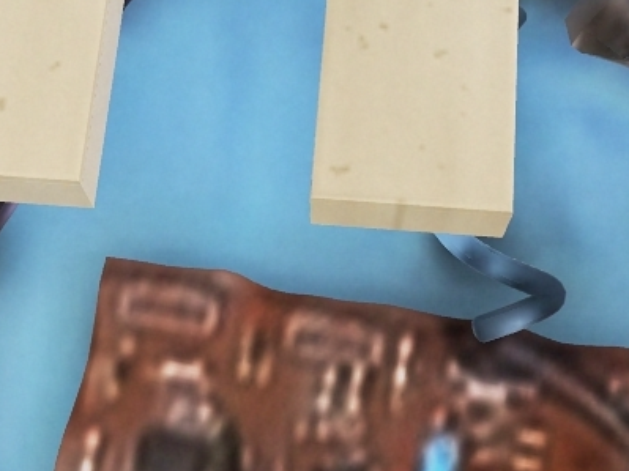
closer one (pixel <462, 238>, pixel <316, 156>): Pixel <316, 156>
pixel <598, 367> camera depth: 18 centimeters
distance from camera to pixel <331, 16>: 13 centimeters
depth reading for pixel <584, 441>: 18 centimeters
